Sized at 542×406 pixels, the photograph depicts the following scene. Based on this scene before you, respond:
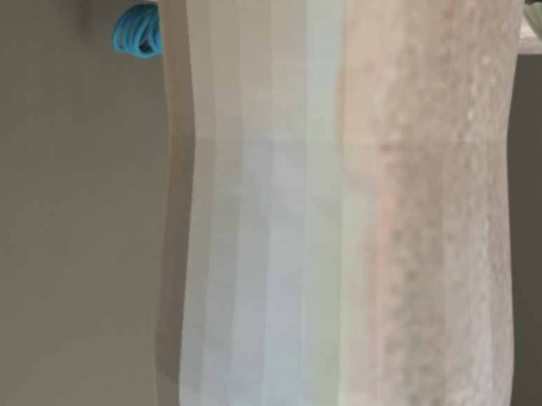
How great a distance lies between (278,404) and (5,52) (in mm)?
859

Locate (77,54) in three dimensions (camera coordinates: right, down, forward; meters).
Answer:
(-0.232, -0.179, 1.018)

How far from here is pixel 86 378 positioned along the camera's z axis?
107.6cm

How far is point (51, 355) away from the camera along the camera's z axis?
1004mm

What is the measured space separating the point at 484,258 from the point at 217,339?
0.038 meters

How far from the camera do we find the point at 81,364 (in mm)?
1063

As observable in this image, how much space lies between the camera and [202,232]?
4.53 inches

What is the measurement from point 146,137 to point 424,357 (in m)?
1.094

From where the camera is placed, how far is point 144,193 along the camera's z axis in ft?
3.882

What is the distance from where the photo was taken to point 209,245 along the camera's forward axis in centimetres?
11.4

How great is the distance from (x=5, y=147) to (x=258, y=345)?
85.0cm

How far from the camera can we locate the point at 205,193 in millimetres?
115

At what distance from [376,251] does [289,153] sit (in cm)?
1.7

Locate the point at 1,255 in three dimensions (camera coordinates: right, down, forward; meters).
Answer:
(-0.290, 0.056, 0.910)

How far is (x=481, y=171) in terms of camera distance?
0.114 meters

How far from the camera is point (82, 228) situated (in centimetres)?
104.9

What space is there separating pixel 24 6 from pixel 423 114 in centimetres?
88.8

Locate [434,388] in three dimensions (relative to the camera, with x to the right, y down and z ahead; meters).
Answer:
(0.022, 0.025, 0.110)
